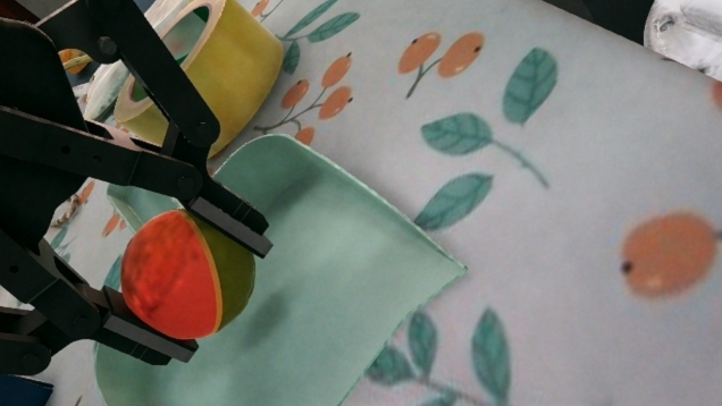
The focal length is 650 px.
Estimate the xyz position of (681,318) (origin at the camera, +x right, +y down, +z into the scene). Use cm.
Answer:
(7.5, 2.7, 15.2)

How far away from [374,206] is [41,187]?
0.115m

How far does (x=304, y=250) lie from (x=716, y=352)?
6.37 inches

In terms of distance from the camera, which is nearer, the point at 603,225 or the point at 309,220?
the point at 603,225

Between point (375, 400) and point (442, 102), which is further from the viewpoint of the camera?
point (442, 102)

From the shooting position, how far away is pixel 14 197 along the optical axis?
19.5 centimetres

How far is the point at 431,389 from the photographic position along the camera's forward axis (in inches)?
7.45

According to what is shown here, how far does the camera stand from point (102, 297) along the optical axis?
230 millimetres

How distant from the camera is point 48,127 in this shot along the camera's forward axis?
0.187 metres

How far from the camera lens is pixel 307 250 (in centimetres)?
26.7

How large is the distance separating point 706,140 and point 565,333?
64mm

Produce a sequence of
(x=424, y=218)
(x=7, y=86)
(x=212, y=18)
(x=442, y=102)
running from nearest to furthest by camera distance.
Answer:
(x=7, y=86) < (x=424, y=218) < (x=442, y=102) < (x=212, y=18)

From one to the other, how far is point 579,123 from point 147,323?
0.163 meters

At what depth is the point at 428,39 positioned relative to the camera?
0.297 meters

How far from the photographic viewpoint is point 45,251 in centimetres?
21.7

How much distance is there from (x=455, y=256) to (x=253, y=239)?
0.075 meters

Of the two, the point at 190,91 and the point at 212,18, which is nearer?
the point at 190,91

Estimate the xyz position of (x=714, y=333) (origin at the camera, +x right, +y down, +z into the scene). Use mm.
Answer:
(79, 29, 146)

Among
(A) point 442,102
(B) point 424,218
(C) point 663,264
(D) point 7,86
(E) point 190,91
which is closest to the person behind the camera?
(C) point 663,264

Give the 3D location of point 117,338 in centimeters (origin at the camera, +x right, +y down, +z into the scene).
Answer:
(-8.6, 4.8, 22.8)

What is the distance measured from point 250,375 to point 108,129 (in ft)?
0.342

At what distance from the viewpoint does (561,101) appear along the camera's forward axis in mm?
218

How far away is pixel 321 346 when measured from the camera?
22.9 cm
